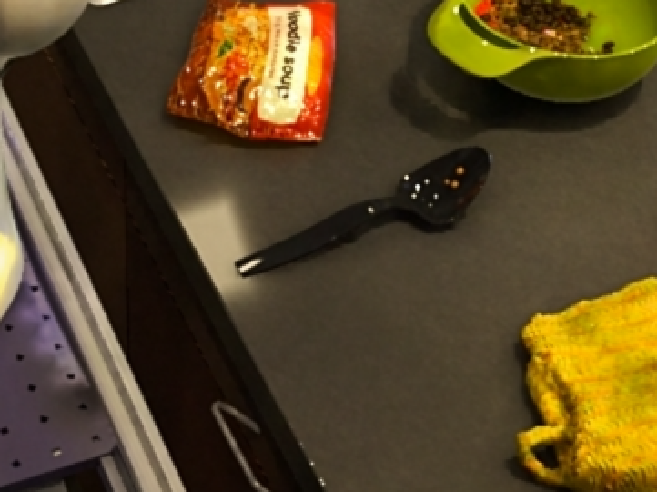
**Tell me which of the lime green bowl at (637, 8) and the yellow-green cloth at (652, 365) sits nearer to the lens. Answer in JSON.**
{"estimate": "yellow-green cloth"}

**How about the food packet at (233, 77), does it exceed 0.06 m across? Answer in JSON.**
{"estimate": true}

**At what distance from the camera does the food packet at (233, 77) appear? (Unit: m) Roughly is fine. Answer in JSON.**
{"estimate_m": 1.4}

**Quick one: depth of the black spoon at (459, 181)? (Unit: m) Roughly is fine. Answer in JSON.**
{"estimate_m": 1.3}

